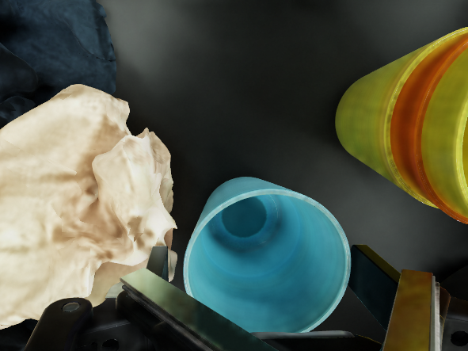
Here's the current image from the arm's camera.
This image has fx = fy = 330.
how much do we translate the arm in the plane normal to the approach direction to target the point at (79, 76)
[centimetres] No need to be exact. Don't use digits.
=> Left ten centimetres / up nine centimetres.
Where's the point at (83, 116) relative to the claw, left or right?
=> Left.
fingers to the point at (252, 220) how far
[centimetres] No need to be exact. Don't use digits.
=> Six centimetres.
